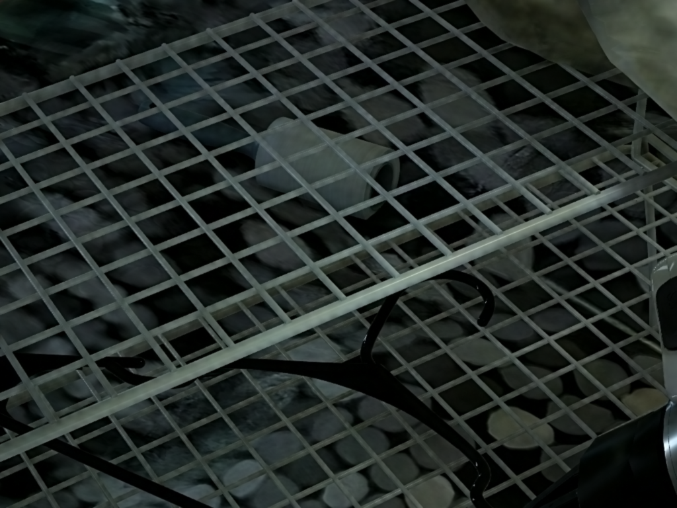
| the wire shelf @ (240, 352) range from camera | 70.5 centimeters. |
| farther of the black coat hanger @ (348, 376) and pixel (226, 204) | Pixel (226, 204). |
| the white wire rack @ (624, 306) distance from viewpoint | 100.5 centimeters. |
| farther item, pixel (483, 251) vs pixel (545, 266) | Pixel (545, 266). |
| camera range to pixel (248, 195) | 78.9 centimeters. |
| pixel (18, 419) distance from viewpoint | 117.9 centimeters. |
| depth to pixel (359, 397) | 113.4 centimeters. |
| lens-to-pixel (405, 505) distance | 106.8 centimeters. |
